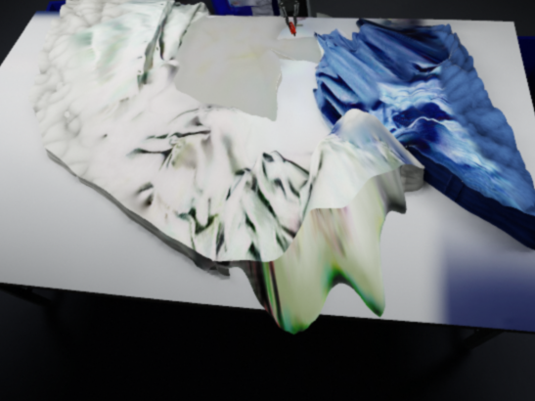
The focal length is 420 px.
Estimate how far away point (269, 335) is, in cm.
216.6
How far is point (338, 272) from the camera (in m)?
1.293
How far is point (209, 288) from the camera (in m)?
1.432
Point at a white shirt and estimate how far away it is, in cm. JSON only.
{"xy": [250, 46], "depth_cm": 196.7}
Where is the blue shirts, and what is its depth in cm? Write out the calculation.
Location: (503, 192)
Edges: (453, 201), (506, 121)
Size in pixels = √((506 − 453)² + (201 − 121)²) = 96 px
True size ≈ 33.8 cm
Depth = focal length × true size ÷ size in pixels = 420 × 33.8 ÷ 96 = 147.9 cm
